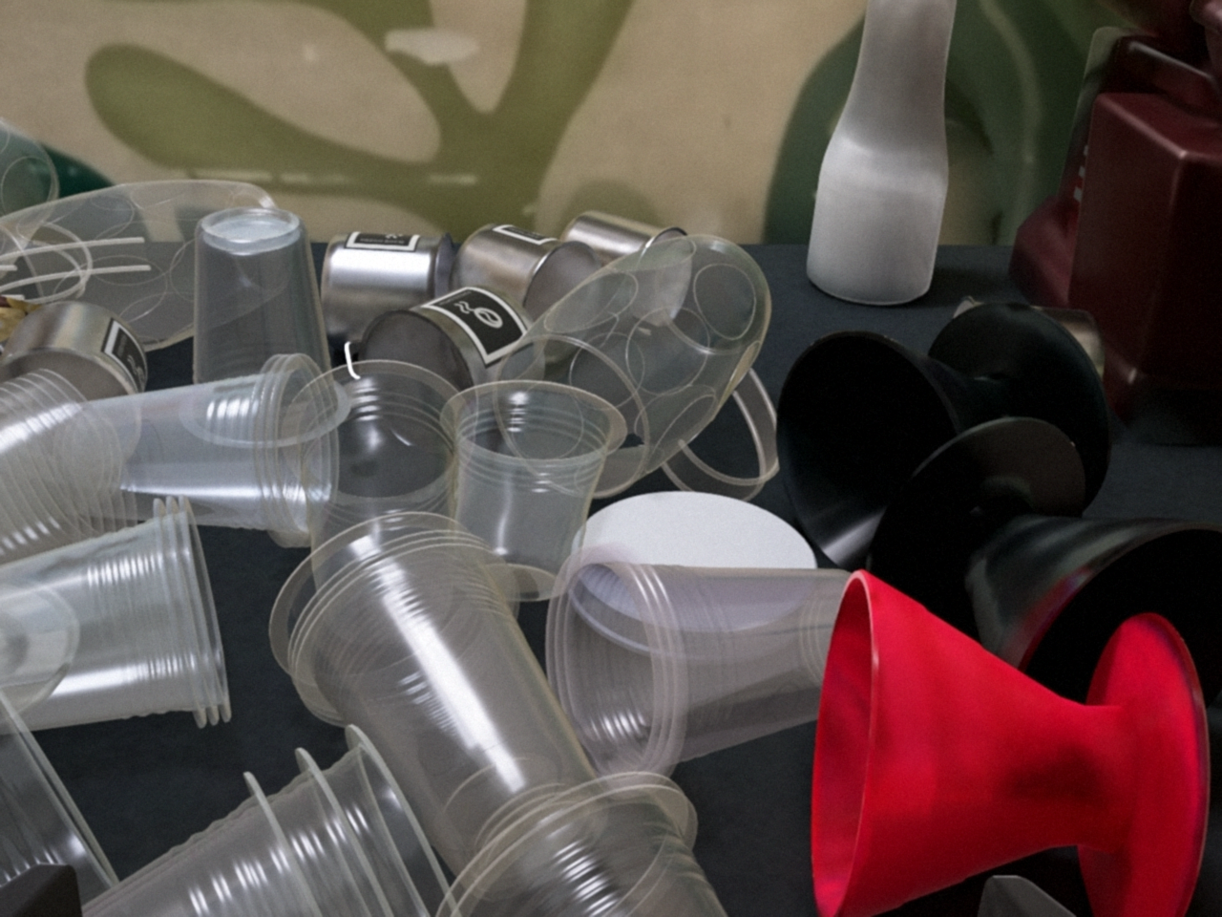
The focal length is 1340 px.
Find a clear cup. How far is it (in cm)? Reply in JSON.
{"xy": [149, 608], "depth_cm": 36.3}
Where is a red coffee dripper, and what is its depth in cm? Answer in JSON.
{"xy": [893, 799], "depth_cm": 29.5}
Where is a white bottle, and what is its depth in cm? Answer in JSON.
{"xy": [891, 208], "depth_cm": 66.3}
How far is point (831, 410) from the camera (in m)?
0.492
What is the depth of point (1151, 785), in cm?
31.3
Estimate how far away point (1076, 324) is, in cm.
56.4
